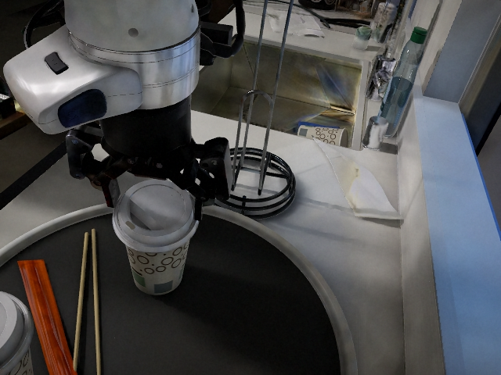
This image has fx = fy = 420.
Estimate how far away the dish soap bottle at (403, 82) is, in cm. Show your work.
Physical size ≈ 4.7 cm
Edge pixels: (390, 78), (413, 86)
Size in pixels = √((413 − 390)² + (86 − 78)²) = 24 px
Distance from the camera = focal length × physical size ÷ size in pixels = 420 × 4.7 ÷ 24 = 82.2 cm
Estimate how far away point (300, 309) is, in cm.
52.3
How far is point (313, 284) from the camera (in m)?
0.55
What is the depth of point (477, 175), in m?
0.66
